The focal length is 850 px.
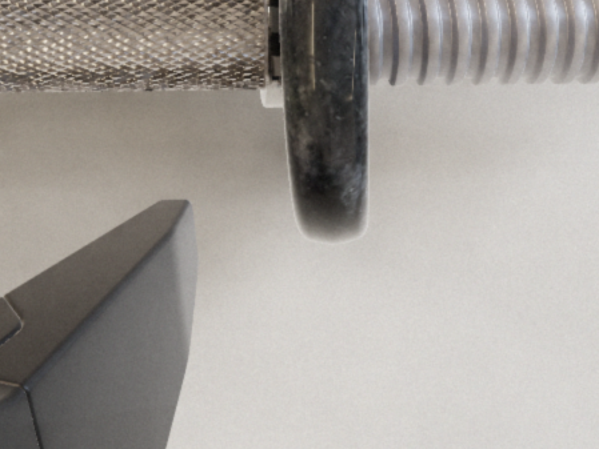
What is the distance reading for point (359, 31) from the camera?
0.467 feet

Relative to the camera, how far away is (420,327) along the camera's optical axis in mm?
230

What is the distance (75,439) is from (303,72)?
87 millimetres

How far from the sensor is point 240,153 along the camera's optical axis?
23.0 centimetres

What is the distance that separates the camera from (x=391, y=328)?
22.9cm

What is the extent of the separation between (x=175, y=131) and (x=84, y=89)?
0.050 metres

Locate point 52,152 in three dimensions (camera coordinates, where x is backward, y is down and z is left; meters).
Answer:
(-0.224, -0.019, 0.065)

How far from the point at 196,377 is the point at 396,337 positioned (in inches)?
2.14

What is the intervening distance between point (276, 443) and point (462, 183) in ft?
0.284

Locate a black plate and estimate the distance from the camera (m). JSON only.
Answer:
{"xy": [339, 179], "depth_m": 0.155}

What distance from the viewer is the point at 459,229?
23.4cm

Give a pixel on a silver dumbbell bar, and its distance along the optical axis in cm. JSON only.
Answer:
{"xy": [103, 36], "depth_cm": 17.0}

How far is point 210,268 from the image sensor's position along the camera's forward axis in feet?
0.740

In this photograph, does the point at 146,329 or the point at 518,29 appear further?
the point at 518,29

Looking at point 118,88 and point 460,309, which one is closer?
point 118,88

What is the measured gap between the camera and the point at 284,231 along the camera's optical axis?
22.9cm

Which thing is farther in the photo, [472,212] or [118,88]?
[472,212]

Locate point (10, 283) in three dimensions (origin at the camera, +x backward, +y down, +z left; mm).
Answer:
(-219, 15, 75)

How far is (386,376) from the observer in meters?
0.228
